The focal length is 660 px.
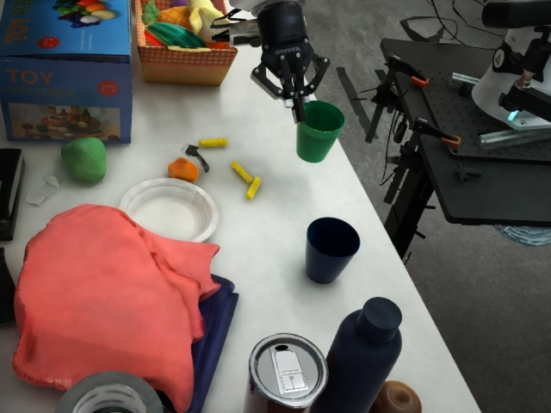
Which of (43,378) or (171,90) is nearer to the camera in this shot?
(43,378)

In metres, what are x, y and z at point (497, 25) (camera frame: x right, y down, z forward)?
(0.240, -0.196, 0.710)

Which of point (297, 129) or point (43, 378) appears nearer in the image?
point (43, 378)

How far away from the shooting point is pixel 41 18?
1.049 m

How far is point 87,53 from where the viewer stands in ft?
3.276

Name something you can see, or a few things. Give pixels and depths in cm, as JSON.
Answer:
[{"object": "green cup", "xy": [314, 139], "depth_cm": 104.0}, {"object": "green toy food", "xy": [85, 151], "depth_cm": 101.7}, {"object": "pink cloth", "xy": [66, 317], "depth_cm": 80.8}, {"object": "blue cup", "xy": [331, 235], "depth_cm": 100.1}, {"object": "tape roll", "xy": [95, 391], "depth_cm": 71.3}]

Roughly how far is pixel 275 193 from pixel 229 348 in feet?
1.039

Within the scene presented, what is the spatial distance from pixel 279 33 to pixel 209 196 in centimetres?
27.7

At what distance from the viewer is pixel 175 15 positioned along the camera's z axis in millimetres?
1275

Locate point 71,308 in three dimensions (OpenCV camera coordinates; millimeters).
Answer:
(-253, 126, 816)

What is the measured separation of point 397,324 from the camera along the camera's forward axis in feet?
2.259

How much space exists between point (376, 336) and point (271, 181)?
1.611 feet

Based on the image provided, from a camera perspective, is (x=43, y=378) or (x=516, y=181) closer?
(x=43, y=378)

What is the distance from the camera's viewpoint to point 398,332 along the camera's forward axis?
2.366 ft

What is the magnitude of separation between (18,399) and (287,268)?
41.3cm

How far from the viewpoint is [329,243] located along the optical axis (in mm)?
1010

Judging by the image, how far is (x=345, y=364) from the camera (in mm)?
723

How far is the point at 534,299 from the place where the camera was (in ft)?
7.325
